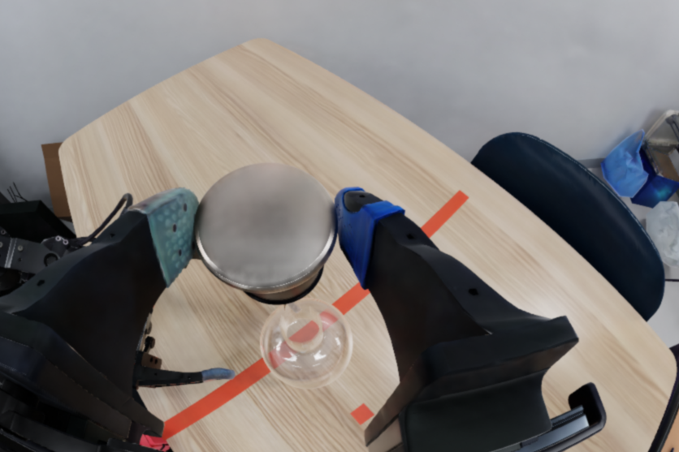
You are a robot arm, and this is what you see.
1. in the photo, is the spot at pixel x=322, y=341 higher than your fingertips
No
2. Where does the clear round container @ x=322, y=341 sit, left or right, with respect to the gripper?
Right
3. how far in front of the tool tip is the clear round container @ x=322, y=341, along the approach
Approximately 1.5 in
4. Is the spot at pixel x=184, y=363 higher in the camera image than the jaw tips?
No
